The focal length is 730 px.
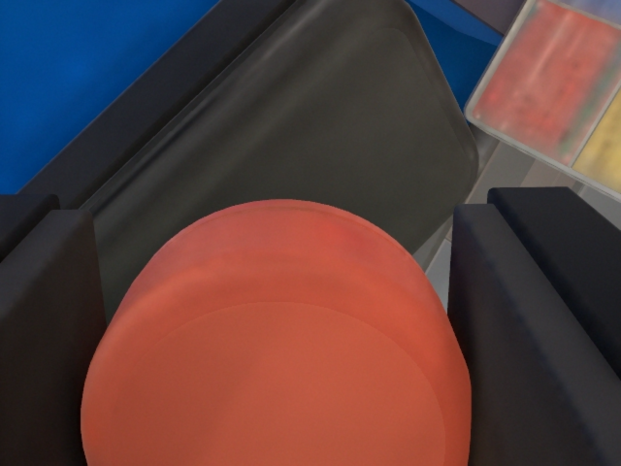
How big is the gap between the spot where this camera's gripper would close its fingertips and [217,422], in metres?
0.013

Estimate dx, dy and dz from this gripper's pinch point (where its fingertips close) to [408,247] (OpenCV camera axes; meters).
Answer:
(0.039, -0.005, 0.208)

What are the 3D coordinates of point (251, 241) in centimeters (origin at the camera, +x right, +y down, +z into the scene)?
(-0.4, 0.1, 5.2)

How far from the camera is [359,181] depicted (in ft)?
0.794

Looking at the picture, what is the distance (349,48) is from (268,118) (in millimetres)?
32

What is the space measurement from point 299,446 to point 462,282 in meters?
0.017

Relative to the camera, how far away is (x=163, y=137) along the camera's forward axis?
222mm

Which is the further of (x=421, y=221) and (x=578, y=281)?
(x=421, y=221)

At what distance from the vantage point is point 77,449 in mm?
54

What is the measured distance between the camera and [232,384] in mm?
51

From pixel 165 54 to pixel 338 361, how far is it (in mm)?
215

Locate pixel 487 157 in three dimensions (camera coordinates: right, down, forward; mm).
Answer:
(85, -36, 350)

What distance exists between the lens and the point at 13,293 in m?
0.044

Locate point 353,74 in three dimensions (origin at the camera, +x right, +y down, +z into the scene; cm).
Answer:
(1.3, -4.8, 22.0)

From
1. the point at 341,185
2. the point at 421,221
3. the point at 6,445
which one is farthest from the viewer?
the point at 421,221

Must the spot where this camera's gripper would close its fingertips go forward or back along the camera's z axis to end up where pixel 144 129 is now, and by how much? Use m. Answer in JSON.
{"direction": "forward", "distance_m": 0.163}

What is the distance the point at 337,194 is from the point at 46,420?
0.638 ft

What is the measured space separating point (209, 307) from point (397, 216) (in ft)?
0.705

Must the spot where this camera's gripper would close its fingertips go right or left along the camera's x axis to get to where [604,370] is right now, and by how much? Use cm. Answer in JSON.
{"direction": "right", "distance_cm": 1.7}

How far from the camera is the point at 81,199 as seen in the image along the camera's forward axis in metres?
0.222

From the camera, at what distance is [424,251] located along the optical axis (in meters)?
0.362

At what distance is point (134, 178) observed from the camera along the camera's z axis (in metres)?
0.215

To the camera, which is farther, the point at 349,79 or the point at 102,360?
the point at 349,79

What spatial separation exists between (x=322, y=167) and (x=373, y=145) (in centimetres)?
2.0

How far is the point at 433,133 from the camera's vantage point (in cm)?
25.1

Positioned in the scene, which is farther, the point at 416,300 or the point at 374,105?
the point at 374,105

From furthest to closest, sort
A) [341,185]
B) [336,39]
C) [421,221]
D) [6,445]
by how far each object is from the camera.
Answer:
[421,221], [341,185], [336,39], [6,445]
